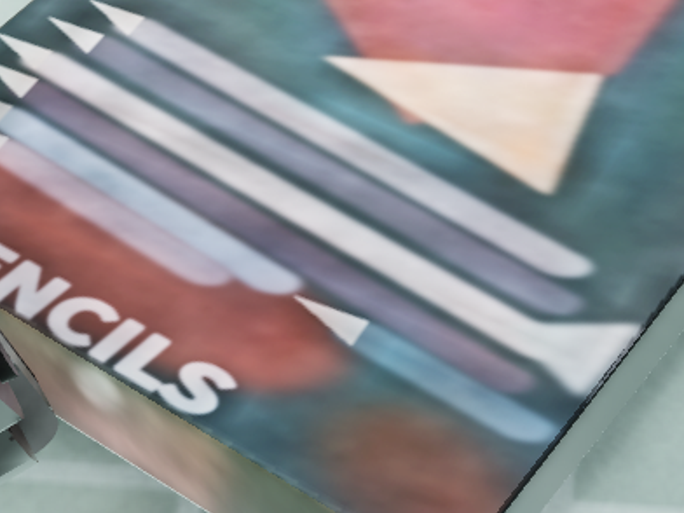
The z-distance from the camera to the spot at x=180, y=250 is 222 millimeters.
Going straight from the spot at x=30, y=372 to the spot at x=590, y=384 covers 64 millimeters.
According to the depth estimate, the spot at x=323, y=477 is 203 millimeters from the camera.
